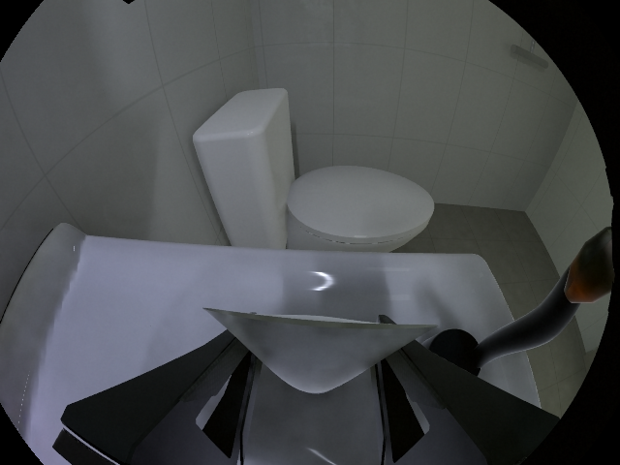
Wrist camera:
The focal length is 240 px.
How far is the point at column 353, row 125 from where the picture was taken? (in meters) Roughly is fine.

1.10m

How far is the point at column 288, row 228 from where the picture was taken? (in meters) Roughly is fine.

0.82m

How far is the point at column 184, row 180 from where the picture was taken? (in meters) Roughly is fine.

0.50m

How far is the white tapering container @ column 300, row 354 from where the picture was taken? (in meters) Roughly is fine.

0.06m

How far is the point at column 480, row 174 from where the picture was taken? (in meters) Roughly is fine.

1.19m

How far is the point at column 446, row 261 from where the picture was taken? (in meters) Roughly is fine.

0.17m

